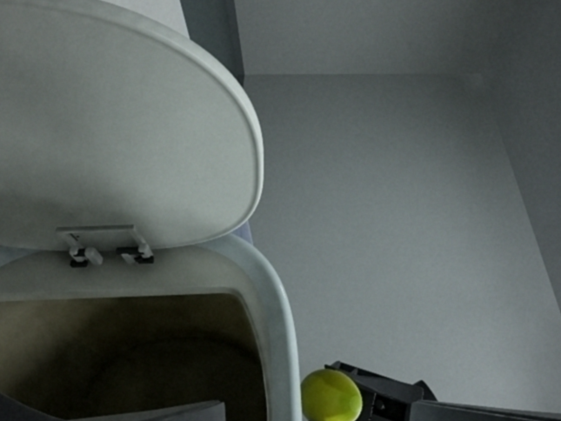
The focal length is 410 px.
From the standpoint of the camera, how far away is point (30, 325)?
0.184m

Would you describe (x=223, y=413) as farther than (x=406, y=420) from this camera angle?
No

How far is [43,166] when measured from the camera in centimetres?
10.5

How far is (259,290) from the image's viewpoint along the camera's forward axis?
0.145 meters

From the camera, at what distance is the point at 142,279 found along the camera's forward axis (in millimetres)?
148

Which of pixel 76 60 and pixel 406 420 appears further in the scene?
pixel 406 420

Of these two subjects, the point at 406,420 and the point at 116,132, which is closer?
the point at 116,132

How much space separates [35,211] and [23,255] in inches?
1.46

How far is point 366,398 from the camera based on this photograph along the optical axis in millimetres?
476

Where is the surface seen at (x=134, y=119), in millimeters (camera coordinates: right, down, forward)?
(-33, -21, 91)

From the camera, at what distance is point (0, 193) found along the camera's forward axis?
0.381 feet

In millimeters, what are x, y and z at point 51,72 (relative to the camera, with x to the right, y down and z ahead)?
(-45, -27, 78)

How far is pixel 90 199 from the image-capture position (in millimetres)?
121

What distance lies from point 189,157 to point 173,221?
0.124 feet

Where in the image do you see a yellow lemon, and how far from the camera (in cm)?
(321, 388), 40.1 cm

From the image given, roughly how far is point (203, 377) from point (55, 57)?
8.46 inches

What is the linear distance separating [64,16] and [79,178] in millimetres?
53

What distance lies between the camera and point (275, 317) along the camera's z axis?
13.9cm
